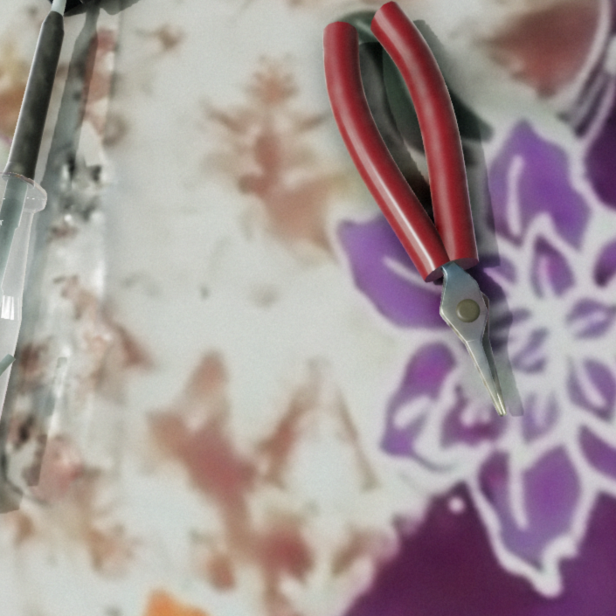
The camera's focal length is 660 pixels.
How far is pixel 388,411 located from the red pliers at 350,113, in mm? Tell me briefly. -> I'd say 73 mm.
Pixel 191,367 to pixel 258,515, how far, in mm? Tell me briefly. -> ~41 mm
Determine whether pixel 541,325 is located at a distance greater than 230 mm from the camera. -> No
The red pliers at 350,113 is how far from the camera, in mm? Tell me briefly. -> Its depth is about 167 mm.
